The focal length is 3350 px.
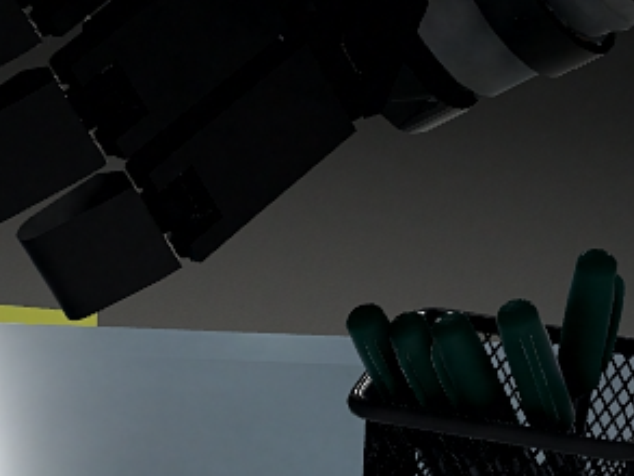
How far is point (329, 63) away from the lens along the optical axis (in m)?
0.859

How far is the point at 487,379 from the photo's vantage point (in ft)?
2.906

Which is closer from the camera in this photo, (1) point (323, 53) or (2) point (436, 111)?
(1) point (323, 53)

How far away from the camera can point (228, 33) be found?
834 millimetres

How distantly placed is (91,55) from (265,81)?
0.167 ft

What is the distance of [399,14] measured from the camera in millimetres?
888

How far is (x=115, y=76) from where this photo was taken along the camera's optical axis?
826 mm

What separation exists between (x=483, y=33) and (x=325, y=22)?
488 millimetres

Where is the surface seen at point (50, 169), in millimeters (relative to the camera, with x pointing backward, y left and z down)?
(-821, 65, -17)

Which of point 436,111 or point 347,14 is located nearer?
point 347,14

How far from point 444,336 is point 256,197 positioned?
0.067 m

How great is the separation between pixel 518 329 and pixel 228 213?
0.082 meters

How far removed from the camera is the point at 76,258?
835 millimetres

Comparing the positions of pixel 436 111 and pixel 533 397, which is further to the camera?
pixel 436 111

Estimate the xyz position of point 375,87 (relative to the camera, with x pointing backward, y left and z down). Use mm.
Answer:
(-862, -15, -39)

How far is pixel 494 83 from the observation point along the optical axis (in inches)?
53.62

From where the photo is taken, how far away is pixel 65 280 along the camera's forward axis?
837 mm
